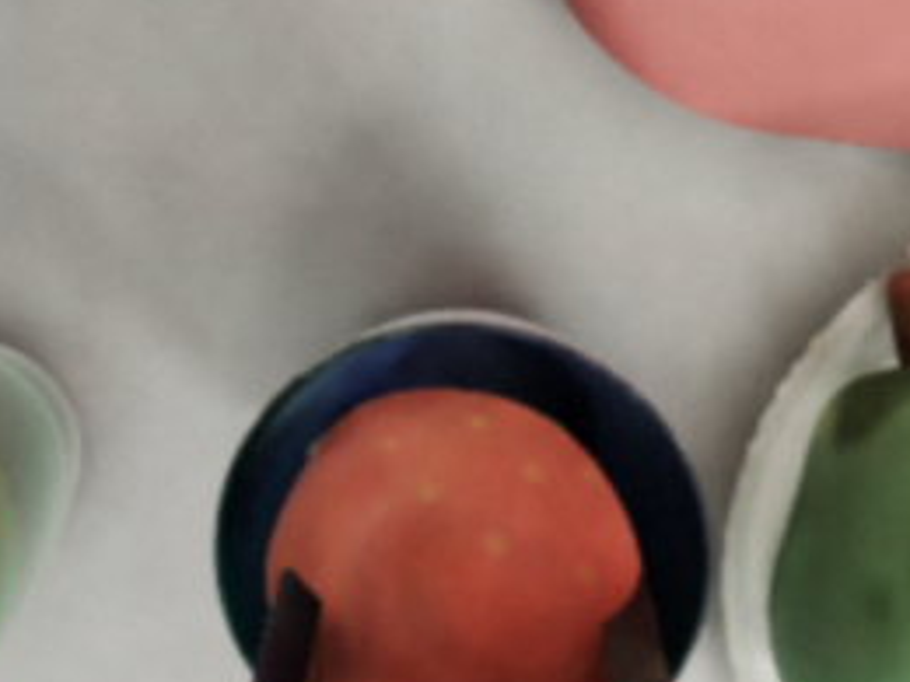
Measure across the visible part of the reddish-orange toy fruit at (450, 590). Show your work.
Real span ~ 4.6 cm
Endpoints: (273, 536), (601, 636)
Apparent span = sqrt((601 - 273)**2 + (636 - 536)**2) = 343 px
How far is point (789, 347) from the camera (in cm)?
25.0
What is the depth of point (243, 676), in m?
0.26
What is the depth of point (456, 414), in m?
0.15
